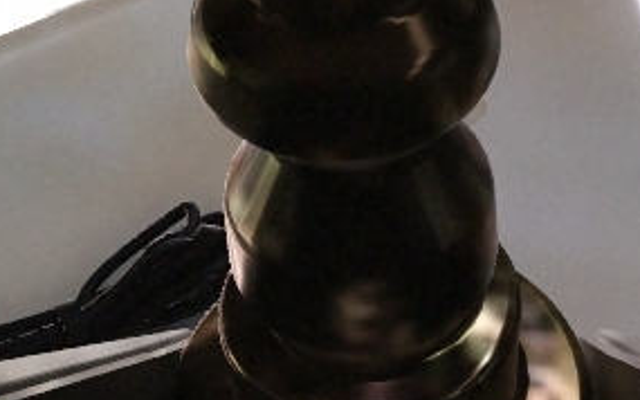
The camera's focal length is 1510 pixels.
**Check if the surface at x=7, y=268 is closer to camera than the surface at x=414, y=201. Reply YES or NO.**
NO

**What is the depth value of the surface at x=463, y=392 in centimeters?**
7.7 centimetres

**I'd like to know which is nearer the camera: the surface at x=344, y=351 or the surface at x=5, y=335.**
the surface at x=344, y=351

